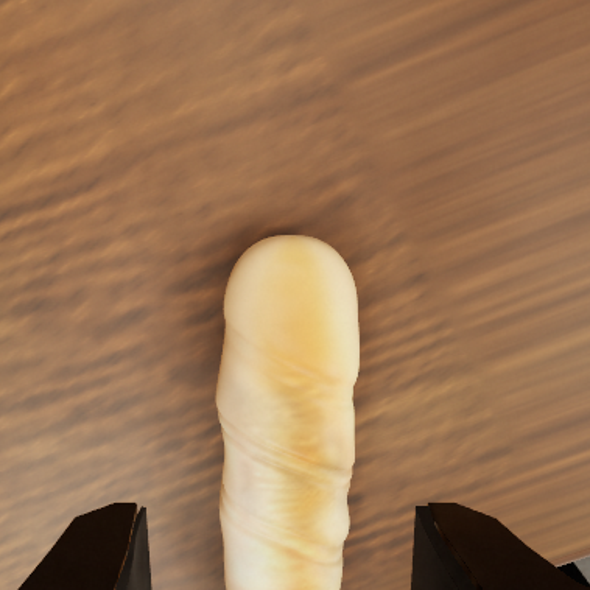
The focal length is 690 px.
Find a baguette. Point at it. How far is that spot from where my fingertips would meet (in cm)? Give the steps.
Where the fingertips would meet: pixel (278, 555), depth ≈ 13.1 cm
Baguette: pixel (287, 544), depth ≈ 15.9 cm
Forward = object depth - fingertip depth = 15.9 - 13.1 = 2.8 cm
Right of the fingertips ≈ 0.4 cm
Down from the fingertips ≈ 0.9 cm
Distance = sqrt(forward^2 + right^2 + down^2) = sqrt(2.8^2 + 0.4^2 + 0.9^2) = 3.0 cm
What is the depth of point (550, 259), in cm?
16.6
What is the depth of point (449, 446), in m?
0.18
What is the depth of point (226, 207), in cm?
16.3
